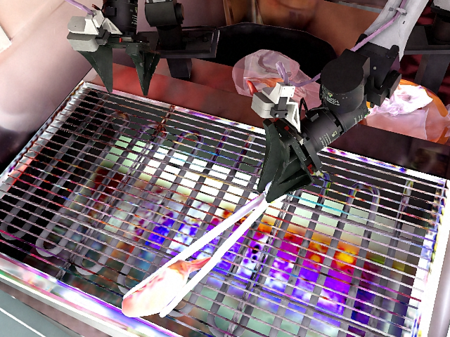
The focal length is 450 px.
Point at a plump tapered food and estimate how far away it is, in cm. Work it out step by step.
Location: (152, 301)
Edges: (127, 316), (202, 258)
Apparent span = √((202 - 127)² + (316 - 258)²) = 95 px
Real span ≈ 13.7 cm
Distance from the camera = focal length · real span / apparent span = 450 · 13.7 / 95 = 64.9 cm
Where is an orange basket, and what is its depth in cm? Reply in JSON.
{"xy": [437, 100], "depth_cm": 97.4}
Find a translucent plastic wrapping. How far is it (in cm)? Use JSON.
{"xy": [431, 118], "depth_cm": 95.9}
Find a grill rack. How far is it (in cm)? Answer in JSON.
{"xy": [27, 147], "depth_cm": 89.9}
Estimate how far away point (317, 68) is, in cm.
170.9
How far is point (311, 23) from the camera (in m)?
1.823
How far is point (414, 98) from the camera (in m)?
1.004
